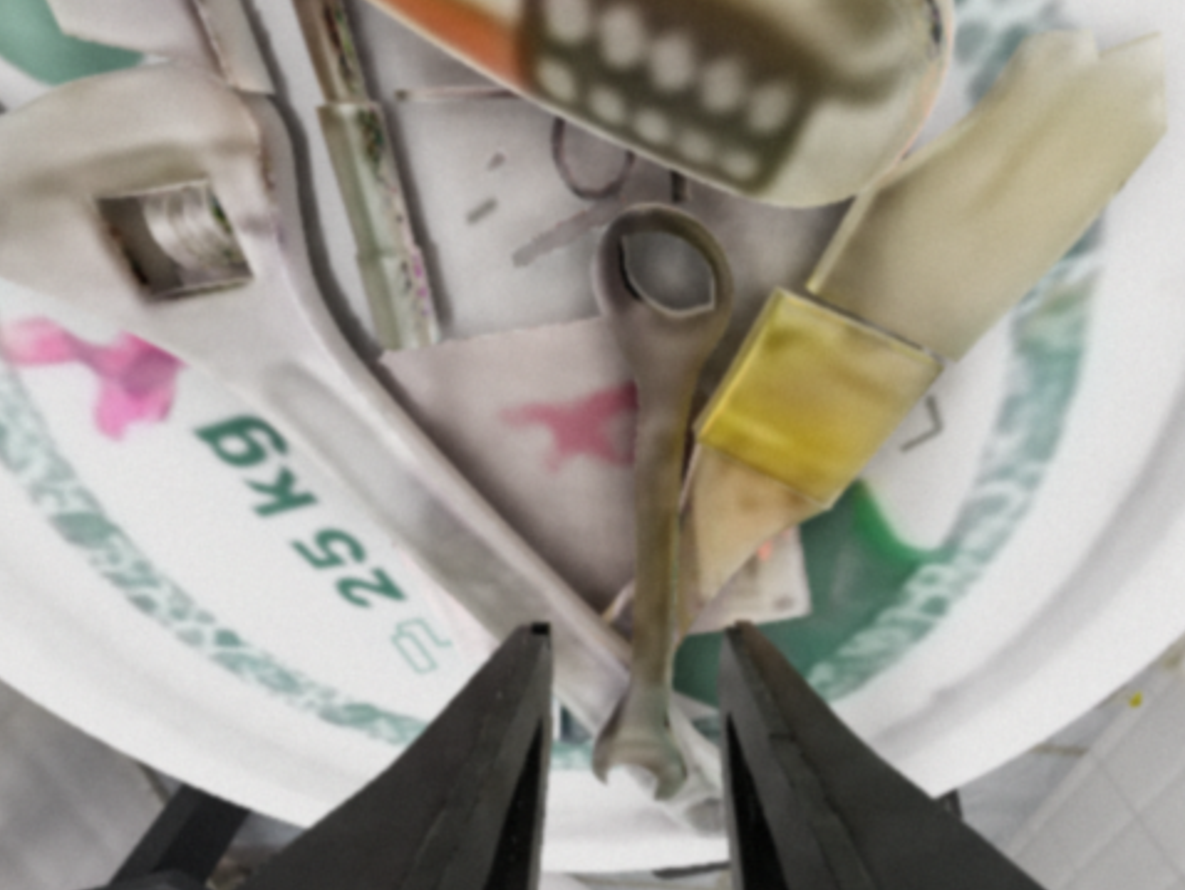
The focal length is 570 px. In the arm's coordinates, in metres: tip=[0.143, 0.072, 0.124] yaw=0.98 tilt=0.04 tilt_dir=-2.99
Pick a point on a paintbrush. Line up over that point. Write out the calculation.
Paintbrush: pixel (1039, 169)
Going straight down, the gripper lands at: (639, 535)
Error right in the picture ≈ 0.060 m
Error up in the picture ≈ 0.065 m
Picture right, in the arm's axes = (cos(yaw), sin(yaw)) = (cos(0.98), sin(0.98)) = (0.557, 0.830)
Picture up, in the arm's axes = (-sin(yaw), cos(yaw)) = (-0.830, 0.557)
Move = error right × picture right + error up × picture up = 0.060 × (0.557, 0.830) + 0.065 × (-0.830, 0.557) = (-0.021, 0.086) m
Target = tip + move = (0.143, 0.072) + (-0.021, 0.086) = (0.122, 0.158) m
Length of the move = √((-0.021)² + 0.086²) = 0.089 m
Already lined up (within 0.02 m)? 0.089 ≥ 0.02, so no
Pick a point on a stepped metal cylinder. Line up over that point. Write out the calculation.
Stepped metal cylinder: pixel (370, 157)
Going straight down, the gripper lands at: (639, 535)
Error right in the picture ≈ -0.042 m
Error up in the picture ≈ 0.068 m
Picture right, in the arm's axes = (cos(yaw), sin(yaw)) = (cos(0.98), sin(0.98)) = (0.557, 0.830)
Picture up, in the arm's axes = (-sin(yaw), cos(yaw)) = (-0.830, 0.557)
Move = error right × picture right + error up × picture up = -0.042 × (0.557, 0.830) + 0.068 × (-0.830, 0.557) = (-0.080, 0.003) m
Target = tip + move = (0.143, 0.072) + (-0.080, 0.003) = (0.063, 0.075) m
Length of the move = √((-0.080)² + 0.003²) = 0.080 m
Already lined up (within 0.02 m)? 0.080 ≥ 0.02, so no
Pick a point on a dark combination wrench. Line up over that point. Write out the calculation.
Dark combination wrench: pixel (680, 353)
Going straight down, the gripper lands at: (639, 535)
Error right in the picture ≈ 0.007 m
Error up in the picture ≈ 0.037 m
Picture right, in the arm's axes = (cos(yaw), sin(yaw)) = (cos(0.98), sin(0.98)) = (0.557, 0.830)
Picture up, in the arm's axes = (-sin(yaw), cos(yaw)) = (-0.830, 0.557)
Move = error right × picture right + error up × picture up = 0.007 × (0.557, 0.830) + 0.037 × (-0.830, 0.557) = (-0.027, 0.026) m
Target = tip + move = (0.143, 0.072) + (-0.027, 0.026) = (0.116, 0.098) m
Length of the move = √((-0.027)² + 0.026²) = 0.037 m
Already lined up (within 0.02 m)? 0.037 ≥ 0.02, so no
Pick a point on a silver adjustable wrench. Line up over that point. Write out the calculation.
Silver adjustable wrench: pixel (65, 216)
Going straight down, the gripper lands at: (639, 535)
Error right in the picture ≈ -0.091 m
Error up in the picture ≈ 0.060 m
Picture right, in the arm's axes = (cos(yaw), sin(yaw)) = (cos(0.98), sin(0.98)) = (0.557, 0.830)
Picture up, in the arm's axes = (-sin(yaw), cos(yaw)) = (-0.830, 0.557)
Move = error right × picture right + error up × picture up = -0.091 × (0.557, 0.830) + 0.060 × (-0.830, 0.557) = (-0.100, -0.042) m
Target = tip + move = (0.143, 0.072) + (-0.100, -0.042) = (0.043, 0.030) m
Length of the move = √((-0.100)² + (-0.042)²) = 0.108 m
Already lined up (within 0.02 m)? 0.108 ≥ 0.02, so no
